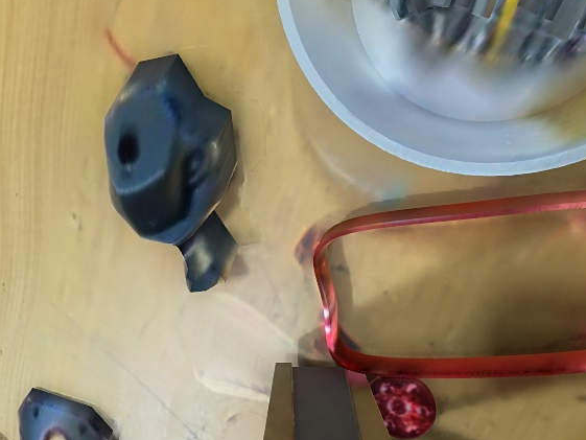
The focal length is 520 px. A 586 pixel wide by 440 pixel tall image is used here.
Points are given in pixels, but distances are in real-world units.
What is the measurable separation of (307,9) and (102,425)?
5.74 inches

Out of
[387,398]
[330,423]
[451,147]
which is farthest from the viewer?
[387,398]

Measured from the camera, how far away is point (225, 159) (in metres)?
0.124

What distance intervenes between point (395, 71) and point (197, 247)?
0.201 ft

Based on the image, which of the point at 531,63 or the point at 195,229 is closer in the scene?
the point at 531,63

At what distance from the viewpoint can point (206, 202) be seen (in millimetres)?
119

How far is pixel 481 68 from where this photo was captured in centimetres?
10.7

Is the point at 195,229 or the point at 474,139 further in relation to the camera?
the point at 195,229

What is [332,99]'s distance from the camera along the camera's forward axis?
0.087 metres

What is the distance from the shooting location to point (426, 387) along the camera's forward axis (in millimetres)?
129

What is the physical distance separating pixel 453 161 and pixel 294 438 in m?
0.064

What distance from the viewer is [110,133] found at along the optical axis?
0.122 meters

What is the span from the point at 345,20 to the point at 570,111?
0.046 metres

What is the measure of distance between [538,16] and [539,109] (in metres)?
0.018

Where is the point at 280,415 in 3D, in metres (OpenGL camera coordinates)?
(-0.003, -0.043, -0.114)

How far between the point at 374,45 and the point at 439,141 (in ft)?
0.105

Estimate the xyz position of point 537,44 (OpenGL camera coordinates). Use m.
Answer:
(0.047, 0.034, -0.102)

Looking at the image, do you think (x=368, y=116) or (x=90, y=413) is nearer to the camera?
(x=368, y=116)

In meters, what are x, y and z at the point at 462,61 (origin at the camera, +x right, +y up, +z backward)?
(0.035, 0.033, -0.107)

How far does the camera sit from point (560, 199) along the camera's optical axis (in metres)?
0.106

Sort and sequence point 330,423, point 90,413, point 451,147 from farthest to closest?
1. point 90,413
2. point 330,423
3. point 451,147

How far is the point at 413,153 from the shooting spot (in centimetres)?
8.5

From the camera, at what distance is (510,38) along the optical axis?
0.104m
